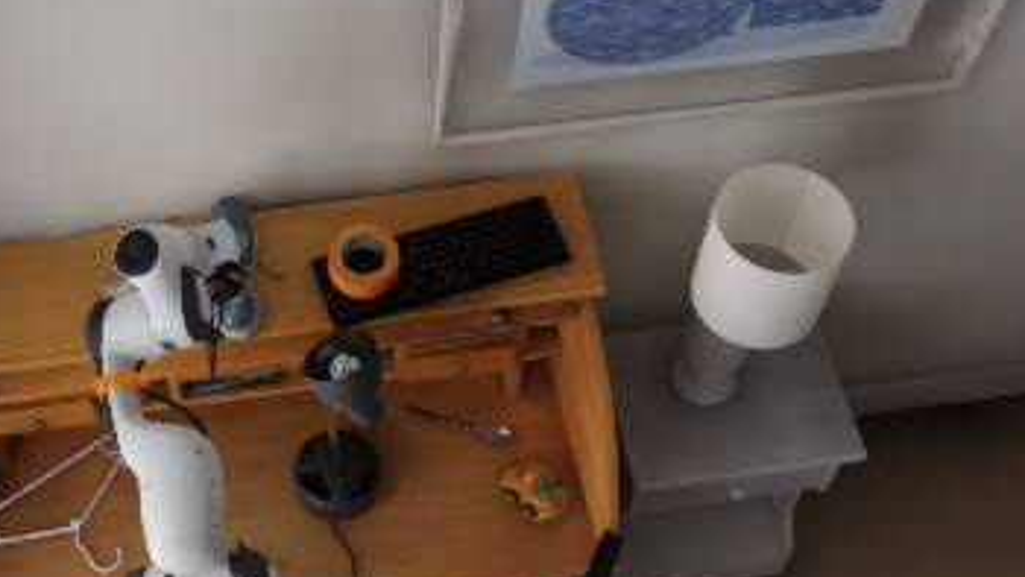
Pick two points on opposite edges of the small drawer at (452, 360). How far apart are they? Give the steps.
Actual size ≈ 19.8 cm
Endpoints: (404, 367), (511, 353)
Apparent size = √((511 − 404)² + (367 − 353)²) = 108 px
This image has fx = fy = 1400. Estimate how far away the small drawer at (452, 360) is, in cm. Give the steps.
Depth = focal length × actual size / apparent size = 1400 × 19.8 / 108 = 256.7 cm
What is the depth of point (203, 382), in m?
2.603
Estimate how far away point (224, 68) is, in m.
2.206
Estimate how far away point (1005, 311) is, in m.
3.212
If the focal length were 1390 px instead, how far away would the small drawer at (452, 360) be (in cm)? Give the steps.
Depth = focal length × actual size / apparent size = 1390 × 19.8 / 108 = 254.8 cm
